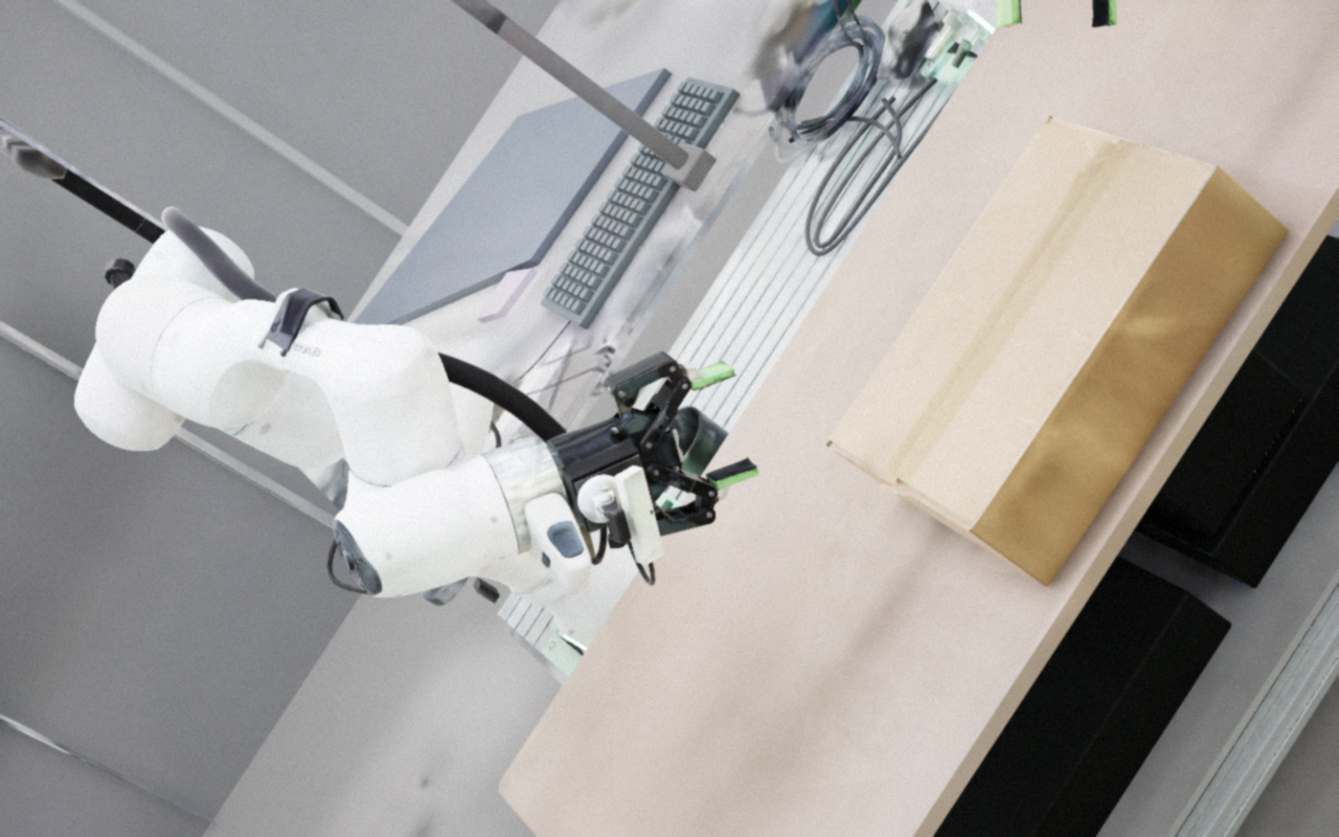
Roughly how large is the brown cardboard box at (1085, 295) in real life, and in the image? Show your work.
Real size: about 35.6 cm
Edges: (934, 518), (1181, 155)
Size in pixels = sqrt((1181 - 934)^2 + (518 - 155)^2) = 439 px
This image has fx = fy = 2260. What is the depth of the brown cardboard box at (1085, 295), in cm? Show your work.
Depth = focal length * real size / size in pixels = 2260 * 35.6 / 439 = 183.3 cm
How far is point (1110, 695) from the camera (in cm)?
269.9
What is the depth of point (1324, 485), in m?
2.737
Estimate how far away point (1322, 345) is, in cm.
272.9
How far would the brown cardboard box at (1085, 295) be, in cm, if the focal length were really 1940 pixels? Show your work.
Depth = focal length * real size / size in pixels = 1940 * 35.6 / 439 = 157.3 cm
